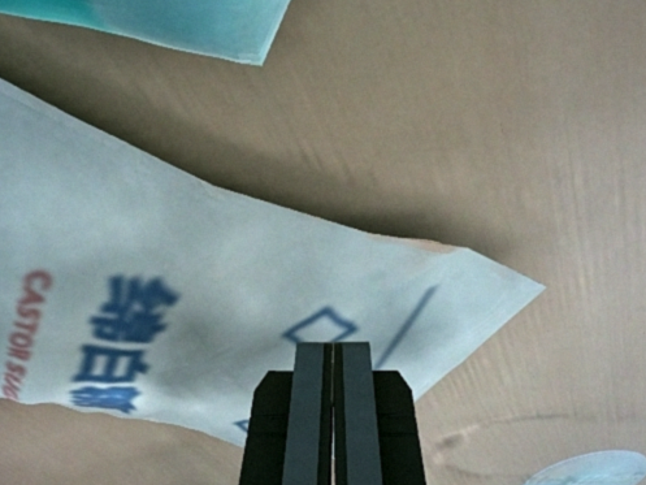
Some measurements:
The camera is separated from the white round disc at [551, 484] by 38 centimetres.
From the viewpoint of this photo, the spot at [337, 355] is 12 centimetres away.
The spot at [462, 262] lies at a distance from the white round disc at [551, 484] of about 25 centimetres.
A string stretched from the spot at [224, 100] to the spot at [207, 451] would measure 19 centimetres.
